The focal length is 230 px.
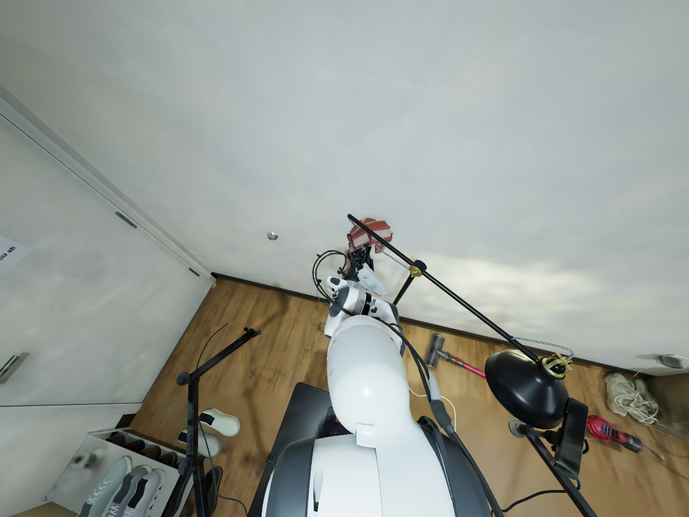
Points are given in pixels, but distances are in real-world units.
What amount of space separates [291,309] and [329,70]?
1.705 m

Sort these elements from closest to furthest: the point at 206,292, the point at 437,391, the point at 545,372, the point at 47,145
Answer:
the point at 437,391, the point at 545,372, the point at 47,145, the point at 206,292

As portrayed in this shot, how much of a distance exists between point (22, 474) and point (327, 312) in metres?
1.702

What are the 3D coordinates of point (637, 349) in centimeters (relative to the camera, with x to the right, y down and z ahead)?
(166.9, 52.0, 128.8)

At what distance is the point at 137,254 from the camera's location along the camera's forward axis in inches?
53.79

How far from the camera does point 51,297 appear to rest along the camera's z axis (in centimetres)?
103.5

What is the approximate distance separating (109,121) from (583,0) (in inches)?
52.25

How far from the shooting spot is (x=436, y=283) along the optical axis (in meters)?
0.694

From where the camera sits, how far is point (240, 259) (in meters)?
1.627

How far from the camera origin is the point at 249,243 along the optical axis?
1.374 meters

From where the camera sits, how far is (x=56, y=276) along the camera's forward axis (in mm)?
1038

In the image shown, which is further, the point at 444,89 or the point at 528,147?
the point at 528,147

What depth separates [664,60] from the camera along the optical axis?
390mm

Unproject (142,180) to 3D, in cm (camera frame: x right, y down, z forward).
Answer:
(-96.9, -37.7, 108.6)

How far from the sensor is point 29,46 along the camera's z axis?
0.657 metres

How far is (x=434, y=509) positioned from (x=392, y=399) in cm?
8.4

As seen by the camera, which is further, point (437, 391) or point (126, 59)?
point (126, 59)
